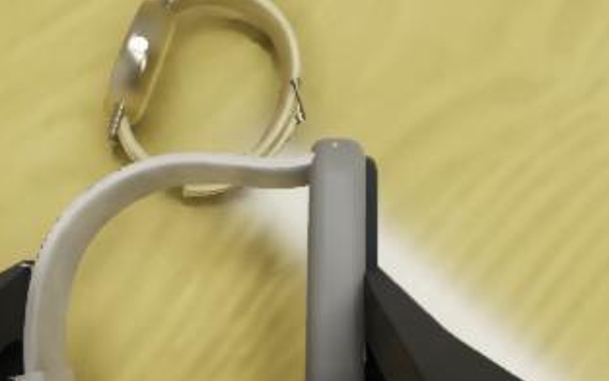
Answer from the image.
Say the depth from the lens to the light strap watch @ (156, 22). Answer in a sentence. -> The light strap watch @ (156, 22) lies at roughly 14.9 cm from the camera.
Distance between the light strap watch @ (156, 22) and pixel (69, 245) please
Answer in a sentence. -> The light strap watch @ (156, 22) and pixel (69, 245) sit about 6.1 cm from each other.
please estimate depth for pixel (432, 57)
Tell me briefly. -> Pixel (432, 57) appears at a camera distance of 18.3 cm.
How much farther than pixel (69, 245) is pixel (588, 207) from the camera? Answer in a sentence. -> The depth of pixel (588, 207) minus the depth of pixel (69, 245) comes out to 6.3 cm.
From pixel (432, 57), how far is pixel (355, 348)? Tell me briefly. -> Straight-line distance, pixel (432, 57) to pixel (355, 348): 10.6 cm.
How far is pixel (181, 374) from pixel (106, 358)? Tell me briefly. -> The distance from pixel (181, 374) to pixel (106, 358) is 2.0 cm.
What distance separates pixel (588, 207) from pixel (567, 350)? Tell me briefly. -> The straight-line distance between pixel (588, 207) and pixel (567, 350) is 3.9 cm.
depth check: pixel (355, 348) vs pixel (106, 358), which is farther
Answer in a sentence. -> Measured from the camera, the farther of pixel (355, 348) and pixel (106, 358) is pixel (106, 358).
